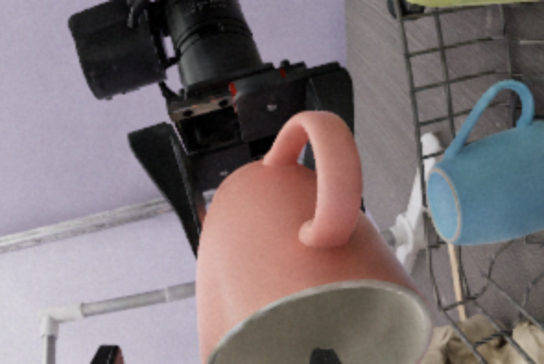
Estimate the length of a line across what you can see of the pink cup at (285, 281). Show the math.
Actual size ≈ 7.0 cm
Edge pixels: (197, 321), (383, 237)
Apparent size = √((383 - 197)² + (321 - 237)²) = 204 px
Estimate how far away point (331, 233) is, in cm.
12.1
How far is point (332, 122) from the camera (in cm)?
12.3
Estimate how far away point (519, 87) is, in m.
0.27
